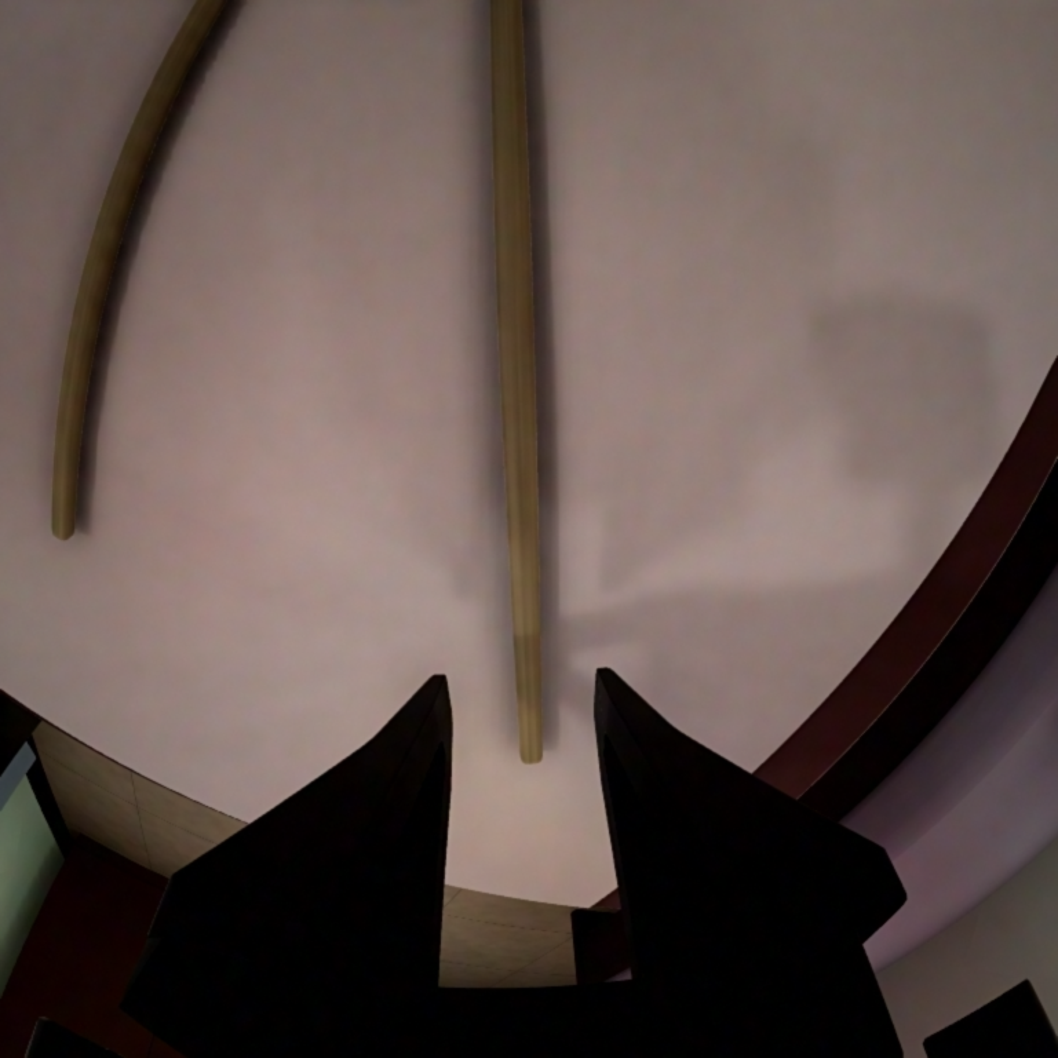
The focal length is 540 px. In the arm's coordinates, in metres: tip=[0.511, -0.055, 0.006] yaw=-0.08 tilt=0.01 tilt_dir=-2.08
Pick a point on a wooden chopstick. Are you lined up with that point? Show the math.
Wooden chopstick: pixel (504, 156)
Going straight down, the gripper lands at: (520, 647)
Offset right in the image ≈ 0.000 m
Offset up in the image ≈ 0.107 m
Image right, in the arm's axes = (cos(yaw), sin(yaw)) = (cos(-0.08), sin(-0.08)) = (0.997, -0.080)
Image up, in the arm's axes = (-sin(yaw), cos(yaw)) = (0.080, 0.997)
Move = offset right × image right + offset up × image up = 0.000 × (0.997, -0.080) + 0.107 × (0.080, 0.997) = (0.009, 0.107) m
Goal = tip + move = (0.511, -0.055) + (0.009, 0.107) = (0.520, 0.052) m
Length of the move = √(0.009² + 0.107²) = 0.107 m
Lined up (within 0.02 m)? 0.107 ≥ 0.02, so no
